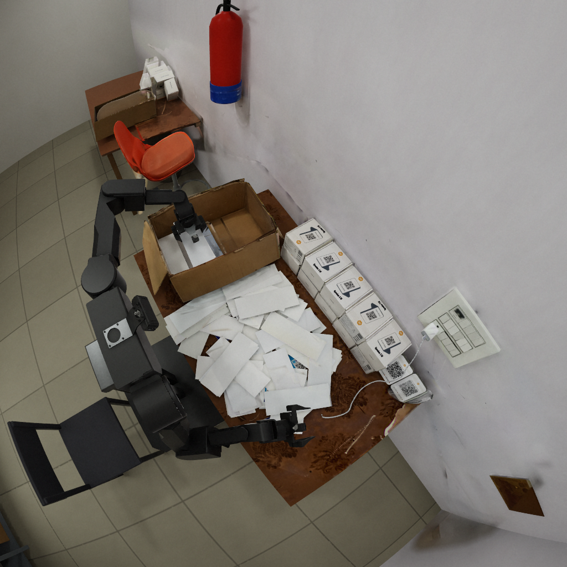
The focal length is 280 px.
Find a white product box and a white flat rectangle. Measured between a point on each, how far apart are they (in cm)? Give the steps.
White product box: pixel (305, 241), depth: about 118.3 cm
White flat rectangle: pixel (276, 299), depth: about 121.9 cm
Difference across the image: about 27.3 cm
Depth difference = 121.9 - 118.3 = 3.6 cm
Total distance = sqrt(difference across the image^2 + depth difference^2) = sqrt(27.3^2 + 3.6^2) = 27.5 cm
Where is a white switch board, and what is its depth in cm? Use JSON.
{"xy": [482, 344], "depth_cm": 72.2}
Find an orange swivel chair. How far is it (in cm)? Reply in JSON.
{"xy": [155, 164], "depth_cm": 152.8}
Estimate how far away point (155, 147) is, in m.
1.601
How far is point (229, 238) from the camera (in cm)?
134.9
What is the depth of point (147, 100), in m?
1.593
